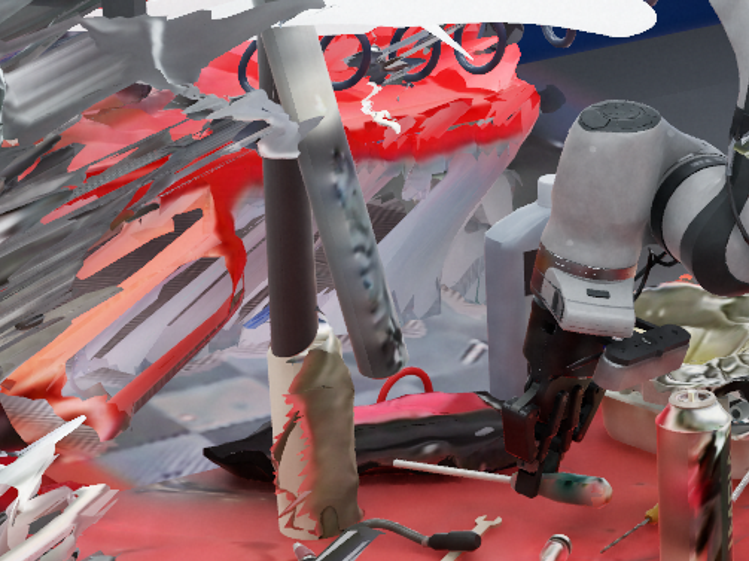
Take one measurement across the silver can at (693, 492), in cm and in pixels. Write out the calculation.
True span ≈ 6.4 cm
Endpoints: (658, 493), (732, 492)
Span in the image = √((732 − 658)² + (493 − 492)²) = 74 px
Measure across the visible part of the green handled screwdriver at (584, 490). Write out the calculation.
True span ≈ 6.8 cm
Endpoints: (540, 484), (611, 495)
Span in the image = √((611 − 540)² + (495 − 484)²) = 72 px
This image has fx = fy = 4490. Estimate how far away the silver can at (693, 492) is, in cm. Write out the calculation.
Depth = focal length × true span ÷ span in the image = 4490 × 6.4 ÷ 74 = 388.3 cm
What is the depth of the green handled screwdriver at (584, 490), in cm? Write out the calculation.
Depth = focal length × true span ÷ span in the image = 4490 × 6.8 ÷ 72 = 424.1 cm
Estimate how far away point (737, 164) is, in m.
3.833
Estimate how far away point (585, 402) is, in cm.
405.2
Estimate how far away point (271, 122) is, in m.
3.439
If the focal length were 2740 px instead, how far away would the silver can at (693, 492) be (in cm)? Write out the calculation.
Depth = focal length × true span ÷ span in the image = 2740 × 6.4 ÷ 74 = 237.0 cm
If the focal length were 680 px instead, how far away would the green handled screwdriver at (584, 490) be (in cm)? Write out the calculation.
Depth = focal length × true span ÷ span in the image = 680 × 6.8 ÷ 72 = 64.2 cm
